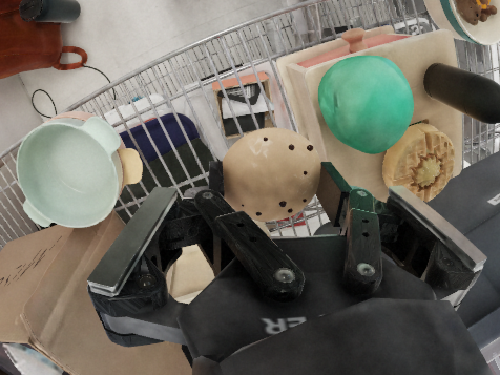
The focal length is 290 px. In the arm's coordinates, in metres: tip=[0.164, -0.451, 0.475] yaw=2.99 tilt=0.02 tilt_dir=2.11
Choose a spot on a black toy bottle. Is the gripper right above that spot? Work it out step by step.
Black toy bottle: pixel (444, 81)
Where the gripper would land: (227, 69)
Error right in the picture ≈ 0.140 m
Error up in the picture ≈ 0.066 m, after correcting for the viewing angle (in raw pixels, the point is below the landing spot)
Picture right, in the arm's axes = (cos(yaw), sin(yaw)) = (cos(2.99), sin(2.99)) = (-0.989, 0.151)
Picture up, in the arm's axes = (-sin(yaw), cos(yaw)) = (-0.151, -0.989)
Move = error right × picture right + error up × picture up = 0.140 × (-0.989, 0.151) + 0.066 × (-0.151, -0.989) = (-0.148, -0.044) m
Target = tip + move = (0.164, -0.451) + (-0.148, -0.044) = (0.016, -0.495) m
Length of the move = √((-0.148)² + (-0.044)²) = 0.154 m
Lined up (within 0.02 m)? 0.154 ≥ 0.02, so no
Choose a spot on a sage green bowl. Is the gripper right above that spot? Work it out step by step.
Sage green bowl: pixel (86, 190)
Where the gripper would land: (227, 69)
Error right in the picture ≈ -0.187 m
Error up in the picture ≈ -0.085 m
Picture right, in the arm's axes = (cos(yaw), sin(yaw)) = (cos(2.99), sin(2.99)) = (-0.989, 0.151)
Picture up, in the arm's axes = (-sin(yaw), cos(yaw)) = (-0.151, -0.989)
Move = error right × picture right + error up × picture up = -0.187 × (-0.989, 0.151) + (-0.085) × (-0.151, -0.989) = (0.198, 0.056) m
Target = tip + move = (0.164, -0.451) + (0.198, 0.056) = (0.362, -0.395) m
Length of the move = √(0.198² + 0.056²) = 0.206 m
Lined up (within 0.02 m)? 0.206 ≥ 0.02, so no
